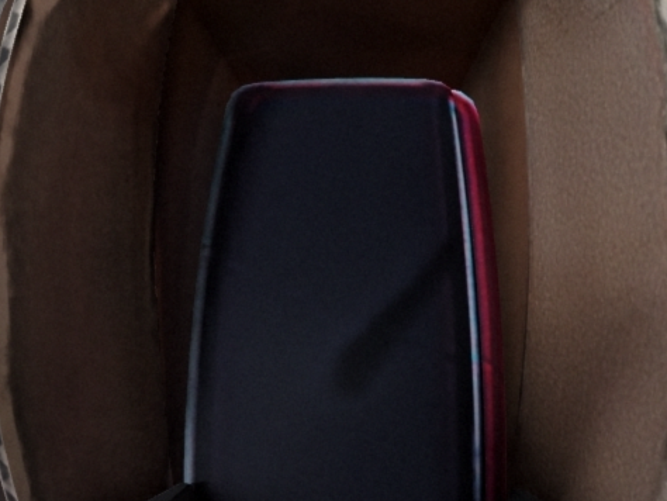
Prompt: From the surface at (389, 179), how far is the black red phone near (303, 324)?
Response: 49 millimeters.

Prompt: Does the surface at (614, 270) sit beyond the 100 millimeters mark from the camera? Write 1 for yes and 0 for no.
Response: 0

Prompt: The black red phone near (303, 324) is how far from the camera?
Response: 114 millimeters.

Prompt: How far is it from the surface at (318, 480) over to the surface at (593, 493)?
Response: 65 millimeters.

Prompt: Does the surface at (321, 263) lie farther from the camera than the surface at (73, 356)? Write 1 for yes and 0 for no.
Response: 1

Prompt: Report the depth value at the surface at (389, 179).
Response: 130 millimeters.

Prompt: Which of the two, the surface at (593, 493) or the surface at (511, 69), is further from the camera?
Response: The surface at (511, 69).

